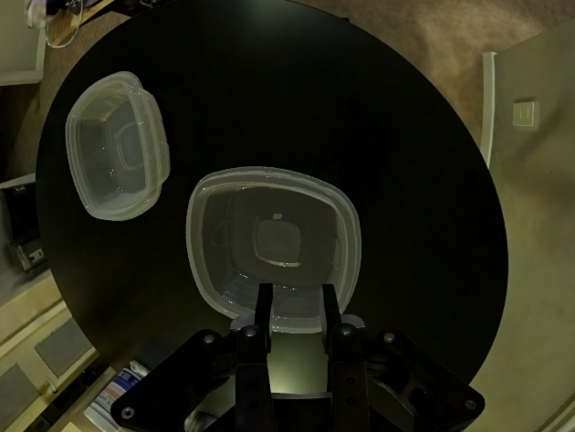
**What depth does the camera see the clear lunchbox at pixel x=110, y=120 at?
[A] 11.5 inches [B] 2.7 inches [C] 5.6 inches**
[A]

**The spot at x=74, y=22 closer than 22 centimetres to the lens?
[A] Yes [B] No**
[B]

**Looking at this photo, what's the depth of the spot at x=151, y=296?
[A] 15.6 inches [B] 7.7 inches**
[A]

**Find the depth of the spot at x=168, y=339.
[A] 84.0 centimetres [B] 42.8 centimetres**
[B]

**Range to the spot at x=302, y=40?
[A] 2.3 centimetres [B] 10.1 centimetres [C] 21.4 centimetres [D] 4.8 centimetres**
[C]

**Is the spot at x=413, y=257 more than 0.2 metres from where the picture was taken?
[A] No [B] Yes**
[B]

